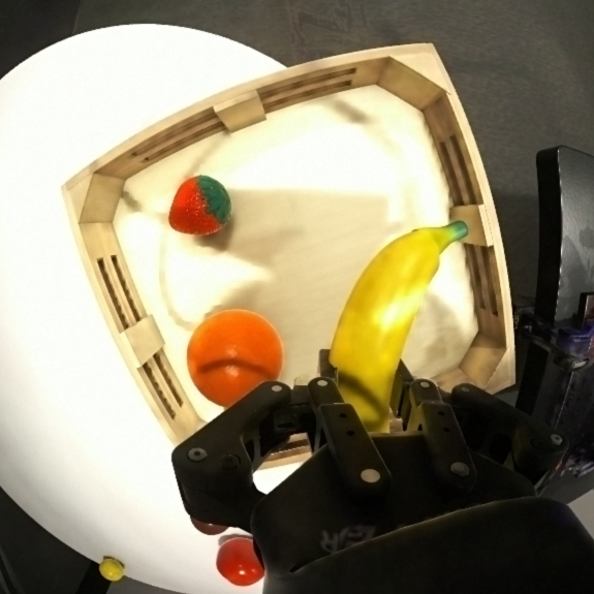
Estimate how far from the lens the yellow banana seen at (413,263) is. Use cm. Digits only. 12.6
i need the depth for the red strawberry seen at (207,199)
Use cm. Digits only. 19.0
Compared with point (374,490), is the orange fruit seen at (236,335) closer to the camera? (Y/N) N
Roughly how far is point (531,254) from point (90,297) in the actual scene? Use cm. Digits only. 135.1
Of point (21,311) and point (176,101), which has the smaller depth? point (176,101)
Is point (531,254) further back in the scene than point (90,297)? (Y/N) Y
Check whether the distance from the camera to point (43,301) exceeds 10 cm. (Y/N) Y
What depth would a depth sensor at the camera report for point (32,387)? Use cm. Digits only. 28.5
